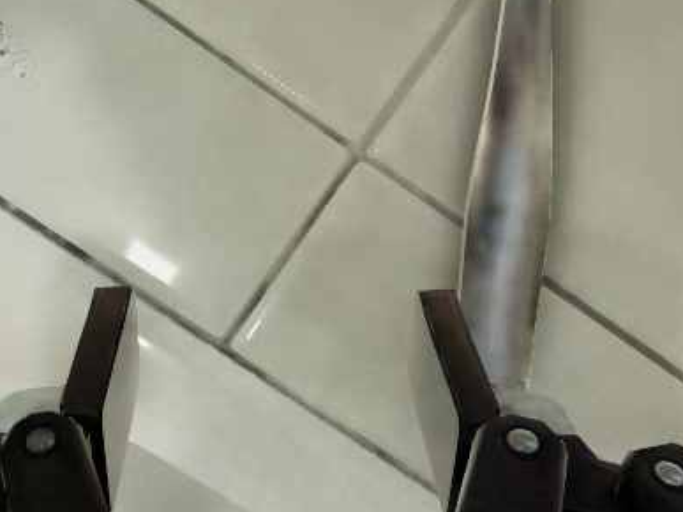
Looking through the camera, the spot at (401,267) is about 0.214 metres away.
The camera sees the spot at (445,209) at a depth of 0.214 metres.
The camera sees the spot at (332,286) at a depth of 0.214 metres.
By my estimate, the spot at (156,150) is 0.204 metres from the camera.
The camera is separated from the spot at (609,2) by 0.208 metres.
